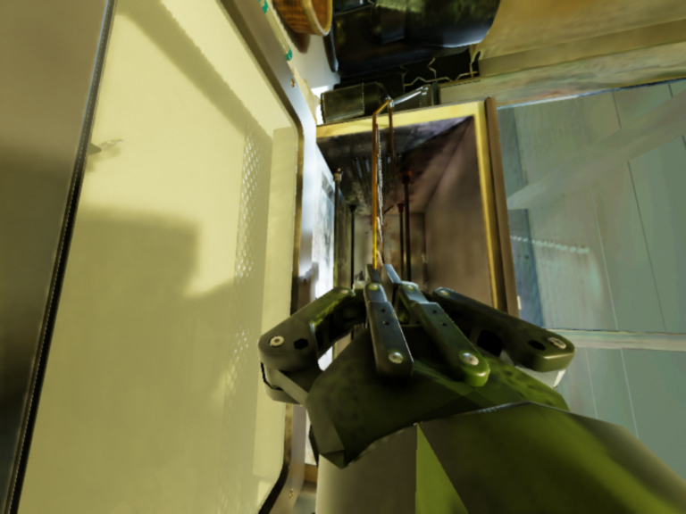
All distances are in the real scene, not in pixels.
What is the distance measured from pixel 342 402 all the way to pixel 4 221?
0.089 metres

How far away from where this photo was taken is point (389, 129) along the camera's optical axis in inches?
8.49

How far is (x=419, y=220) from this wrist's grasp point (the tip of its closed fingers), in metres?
0.337

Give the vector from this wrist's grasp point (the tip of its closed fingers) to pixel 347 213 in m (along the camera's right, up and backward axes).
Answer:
(-0.018, 0.104, -0.249)

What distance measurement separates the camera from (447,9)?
48.0 centimetres

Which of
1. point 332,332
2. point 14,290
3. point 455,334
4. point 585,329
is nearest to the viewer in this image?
point 14,290

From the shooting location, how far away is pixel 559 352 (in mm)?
79

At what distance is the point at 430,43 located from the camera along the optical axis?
0.555 meters

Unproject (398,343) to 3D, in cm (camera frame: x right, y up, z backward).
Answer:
(2.0, -3.2, -7.5)

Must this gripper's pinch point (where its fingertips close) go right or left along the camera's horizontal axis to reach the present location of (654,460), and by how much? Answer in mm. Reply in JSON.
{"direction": "right", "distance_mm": 21}

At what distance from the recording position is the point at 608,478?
0.089ft

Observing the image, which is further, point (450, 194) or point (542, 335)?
point (450, 194)

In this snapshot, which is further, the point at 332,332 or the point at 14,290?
the point at 332,332

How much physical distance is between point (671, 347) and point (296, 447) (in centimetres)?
92.5

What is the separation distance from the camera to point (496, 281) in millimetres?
172

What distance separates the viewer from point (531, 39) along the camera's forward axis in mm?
598

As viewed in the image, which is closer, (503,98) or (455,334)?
(455,334)

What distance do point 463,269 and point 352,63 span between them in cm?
72.0

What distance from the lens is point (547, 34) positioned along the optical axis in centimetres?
58.5

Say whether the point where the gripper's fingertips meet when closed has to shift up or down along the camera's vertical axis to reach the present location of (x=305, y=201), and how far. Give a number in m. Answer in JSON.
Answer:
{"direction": "up", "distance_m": 0.067}

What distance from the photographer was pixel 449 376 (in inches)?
2.79

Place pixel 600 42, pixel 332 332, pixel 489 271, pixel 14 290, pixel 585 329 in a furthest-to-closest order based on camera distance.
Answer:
pixel 600 42 > pixel 585 329 > pixel 489 271 > pixel 332 332 > pixel 14 290

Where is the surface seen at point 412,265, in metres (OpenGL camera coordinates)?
(0.155, -0.019, -0.458)

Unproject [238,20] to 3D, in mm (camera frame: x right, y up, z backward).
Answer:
(-59, 132, -114)

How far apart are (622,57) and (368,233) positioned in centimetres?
89.4

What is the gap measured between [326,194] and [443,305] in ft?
0.738
